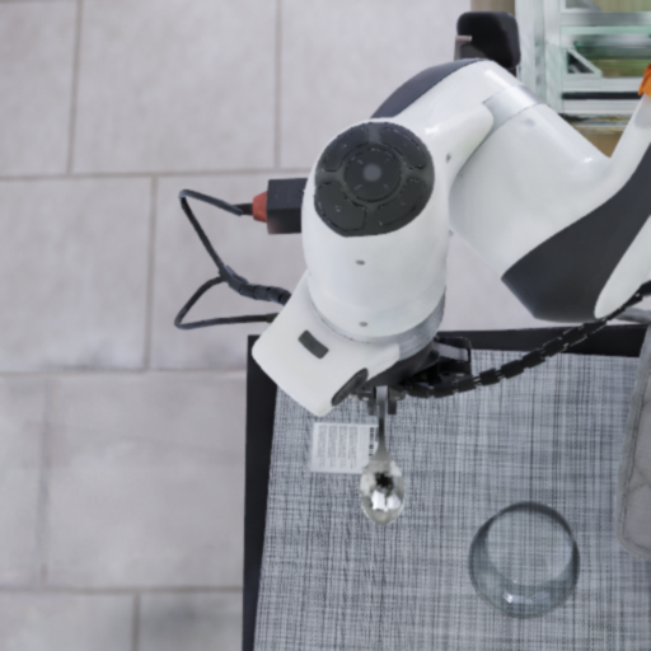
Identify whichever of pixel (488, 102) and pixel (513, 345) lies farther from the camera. pixel (513, 345)
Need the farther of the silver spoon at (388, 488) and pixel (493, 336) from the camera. pixel (493, 336)
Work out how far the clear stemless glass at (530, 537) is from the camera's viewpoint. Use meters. 1.35 m
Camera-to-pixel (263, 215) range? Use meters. 1.09 m
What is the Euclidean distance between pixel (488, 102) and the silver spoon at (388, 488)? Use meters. 0.36 m
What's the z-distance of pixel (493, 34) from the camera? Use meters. 1.50 m
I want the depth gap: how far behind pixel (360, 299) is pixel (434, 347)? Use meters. 0.18 m
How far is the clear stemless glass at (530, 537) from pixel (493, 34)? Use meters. 0.48 m
